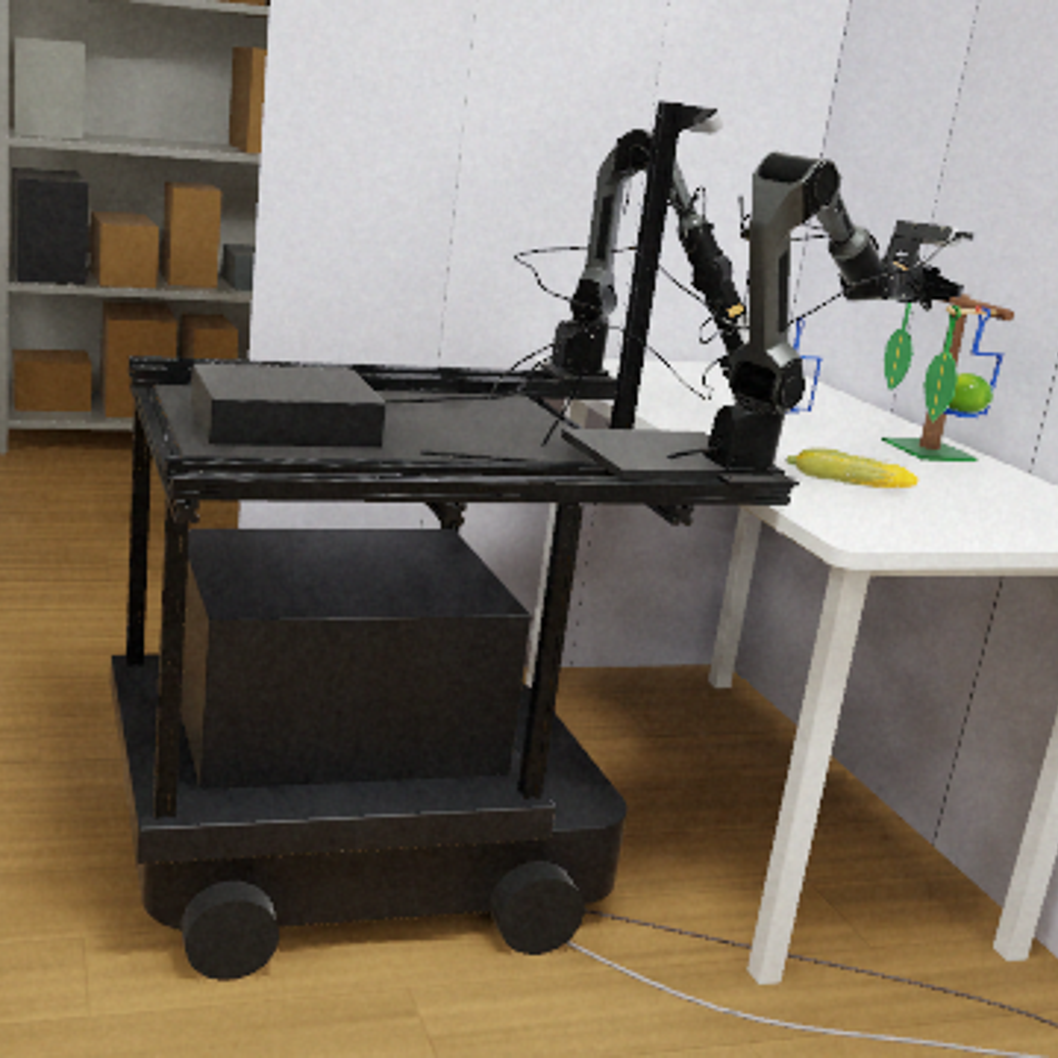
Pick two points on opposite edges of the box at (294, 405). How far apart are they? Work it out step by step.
True size ≈ 30.6 cm
Edges: (191, 405), (384, 405)
Size in the image = 384 - 191 = 193 px
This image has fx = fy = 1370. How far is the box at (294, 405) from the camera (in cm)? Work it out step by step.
Depth = focal length * true size / size in the image = 1370 * 30.6 / 193 = 217.2 cm
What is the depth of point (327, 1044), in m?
1.935
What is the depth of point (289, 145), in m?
2.673
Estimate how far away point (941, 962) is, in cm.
225.4
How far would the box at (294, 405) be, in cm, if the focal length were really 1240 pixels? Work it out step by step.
Depth = focal length * true size / size in the image = 1240 * 30.6 / 193 = 196.6 cm
